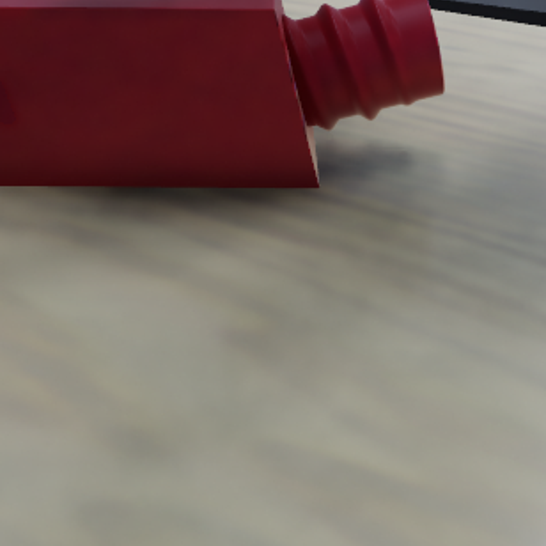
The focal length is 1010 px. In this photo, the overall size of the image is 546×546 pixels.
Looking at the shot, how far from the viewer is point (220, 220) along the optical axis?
0.178 metres

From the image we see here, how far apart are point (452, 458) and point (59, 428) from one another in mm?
47

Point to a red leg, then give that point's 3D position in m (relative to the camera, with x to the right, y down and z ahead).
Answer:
(13, 41), at (-0.046, -0.041, 0.178)

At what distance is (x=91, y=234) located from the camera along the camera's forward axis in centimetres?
17.3

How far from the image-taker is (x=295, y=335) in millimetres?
143

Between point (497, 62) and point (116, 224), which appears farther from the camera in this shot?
point (497, 62)

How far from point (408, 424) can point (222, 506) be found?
27 mm

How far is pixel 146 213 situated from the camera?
0.593 feet

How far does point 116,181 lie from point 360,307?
6.3 centimetres

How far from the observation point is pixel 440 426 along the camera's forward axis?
125 mm

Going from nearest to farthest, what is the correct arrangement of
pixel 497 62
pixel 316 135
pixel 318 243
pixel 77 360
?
pixel 77 360, pixel 318 243, pixel 316 135, pixel 497 62

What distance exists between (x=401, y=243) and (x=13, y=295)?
0.210 ft

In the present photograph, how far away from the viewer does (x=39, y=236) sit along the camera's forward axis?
0.564 feet

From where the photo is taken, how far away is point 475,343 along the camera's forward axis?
0.142m

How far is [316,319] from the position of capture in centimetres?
14.8

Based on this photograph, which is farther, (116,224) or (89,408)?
(116,224)

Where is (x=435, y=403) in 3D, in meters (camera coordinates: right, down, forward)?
(0.021, 0.017, 0.129)

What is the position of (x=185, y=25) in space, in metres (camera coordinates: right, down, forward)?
(-0.015, -0.044, 0.177)
